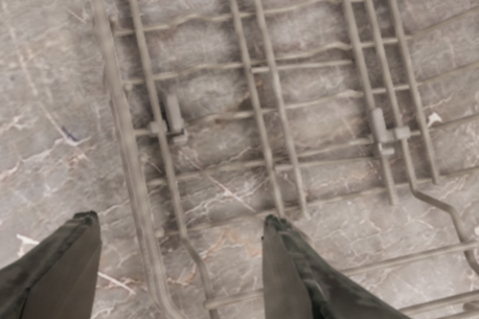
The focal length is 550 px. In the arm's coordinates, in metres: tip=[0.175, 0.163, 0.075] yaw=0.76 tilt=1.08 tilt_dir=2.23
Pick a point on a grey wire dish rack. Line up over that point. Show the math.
Grey wire dish rack: pixel (473, 310)
Spot straight below the gripper: (151, 226)
Offset right in the picture ≈ 0.135 m
Offset up in the picture ≈ -0.031 m
Picture right, in the arm's axes = (cos(yaw), sin(yaw)) = (cos(0.76), sin(0.76)) = (0.725, 0.689)
Picture up, in the arm's axes = (-sin(yaw), cos(yaw)) = (-0.689, 0.725)
Move = offset right × picture right + offset up × picture up = 0.135 × (0.725, 0.689) + (-0.031) × (-0.689, 0.725) = (0.119, 0.071) m
New position = tip + move = (0.175, 0.163) + (0.119, 0.071) = (0.294, 0.234) m
Length of the move = √(0.119² + 0.071²) = 0.139 m
Lined up already (within 0.02 m)? 0.139 ≥ 0.02, so no
